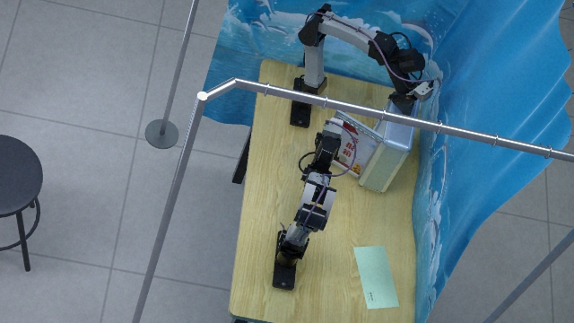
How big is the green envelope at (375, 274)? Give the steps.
Physical size ≈ 21.3 cm
Endpoints: (369, 246), (383, 307)
Apparent size = √((383 - 369)² + (307 - 246)²) = 63 px
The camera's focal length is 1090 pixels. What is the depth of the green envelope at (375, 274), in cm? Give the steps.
Depth = focal length × physical size / apparent size = 1090 × 21.3 / 63 = 368.5 cm
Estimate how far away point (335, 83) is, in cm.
387.9
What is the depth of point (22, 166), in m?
3.728
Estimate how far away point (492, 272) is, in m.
4.506
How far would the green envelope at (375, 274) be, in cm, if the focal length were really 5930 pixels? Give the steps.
Depth = focal length × physical size / apparent size = 5930 × 21.3 / 63 = 2004.9 cm
